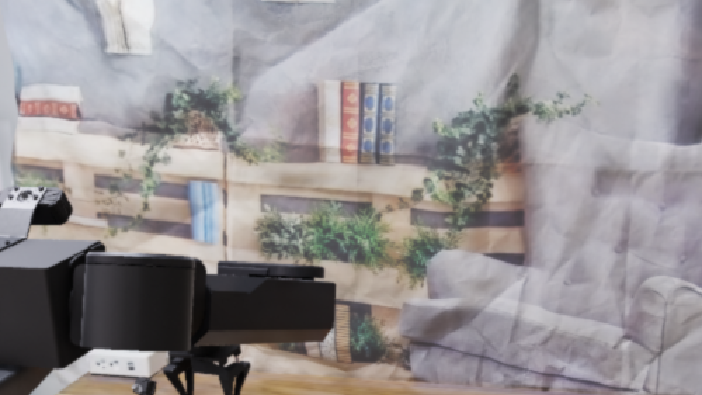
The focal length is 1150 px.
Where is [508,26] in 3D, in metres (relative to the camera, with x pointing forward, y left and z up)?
(1.886, -0.257, 0.279)

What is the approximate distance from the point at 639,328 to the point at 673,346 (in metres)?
0.062

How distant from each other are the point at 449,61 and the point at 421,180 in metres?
0.212

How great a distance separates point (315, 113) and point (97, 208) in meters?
0.517

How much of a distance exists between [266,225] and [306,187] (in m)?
0.110

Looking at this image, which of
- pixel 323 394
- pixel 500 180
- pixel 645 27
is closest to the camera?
pixel 645 27

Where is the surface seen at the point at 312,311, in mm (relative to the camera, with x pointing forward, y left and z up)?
(1535, 52, -152)

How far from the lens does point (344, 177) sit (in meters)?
2.051

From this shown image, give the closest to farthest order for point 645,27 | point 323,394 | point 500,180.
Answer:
point 645,27 → point 500,180 → point 323,394

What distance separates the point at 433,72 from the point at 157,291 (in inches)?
34.77

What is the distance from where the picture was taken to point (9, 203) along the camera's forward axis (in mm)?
1382

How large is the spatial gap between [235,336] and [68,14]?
3.394ft

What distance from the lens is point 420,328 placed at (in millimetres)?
2081

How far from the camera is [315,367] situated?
2198 mm

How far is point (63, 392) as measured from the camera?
2.204m

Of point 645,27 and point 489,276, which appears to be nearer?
point 645,27

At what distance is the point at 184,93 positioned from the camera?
6.866 ft

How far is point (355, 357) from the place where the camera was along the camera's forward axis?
214.9 cm

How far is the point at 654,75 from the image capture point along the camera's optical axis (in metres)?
1.851

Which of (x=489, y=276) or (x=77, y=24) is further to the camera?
(x=77, y=24)

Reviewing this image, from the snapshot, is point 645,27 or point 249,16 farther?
point 249,16

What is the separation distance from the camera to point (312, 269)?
155.8 centimetres

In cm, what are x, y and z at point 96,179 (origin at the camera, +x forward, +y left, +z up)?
(222.1, 49.8, 3.6)
